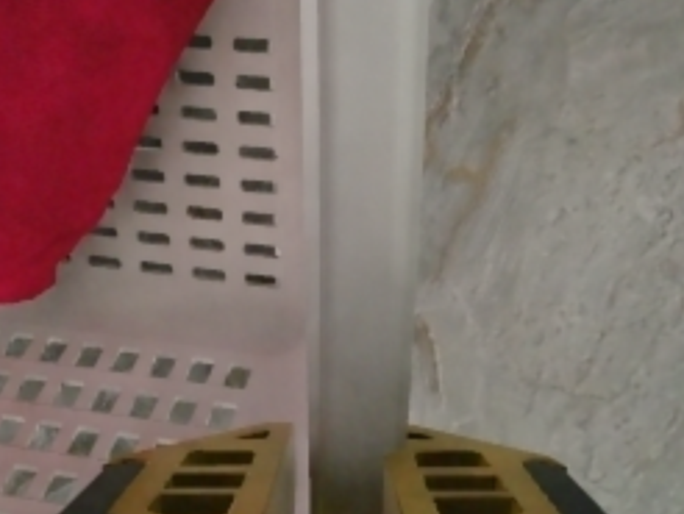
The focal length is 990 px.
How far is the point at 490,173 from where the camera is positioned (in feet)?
0.79

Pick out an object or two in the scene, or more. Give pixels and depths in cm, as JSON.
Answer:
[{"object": "white plastic basket", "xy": [332, 70], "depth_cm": 12.5}]

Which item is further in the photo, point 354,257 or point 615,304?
point 615,304

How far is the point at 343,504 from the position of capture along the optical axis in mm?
156

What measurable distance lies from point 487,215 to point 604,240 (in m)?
0.03

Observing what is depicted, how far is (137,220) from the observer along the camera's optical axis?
0.871 feet

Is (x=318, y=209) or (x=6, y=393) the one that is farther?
(x=6, y=393)

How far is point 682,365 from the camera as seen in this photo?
9.90 inches

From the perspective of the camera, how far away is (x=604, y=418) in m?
0.26

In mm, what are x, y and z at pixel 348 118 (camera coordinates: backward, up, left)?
(-127, 18, -1)

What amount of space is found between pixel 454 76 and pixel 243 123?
0.174 ft

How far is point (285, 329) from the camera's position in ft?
0.87

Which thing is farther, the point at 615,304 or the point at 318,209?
the point at 615,304

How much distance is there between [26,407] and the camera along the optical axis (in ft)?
0.83

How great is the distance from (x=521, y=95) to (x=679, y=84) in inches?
1.38

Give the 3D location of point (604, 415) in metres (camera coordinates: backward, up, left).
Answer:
(-0.263, -0.042, -0.070)

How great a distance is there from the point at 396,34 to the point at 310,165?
2.3cm

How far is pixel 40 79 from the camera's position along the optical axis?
7.10 inches
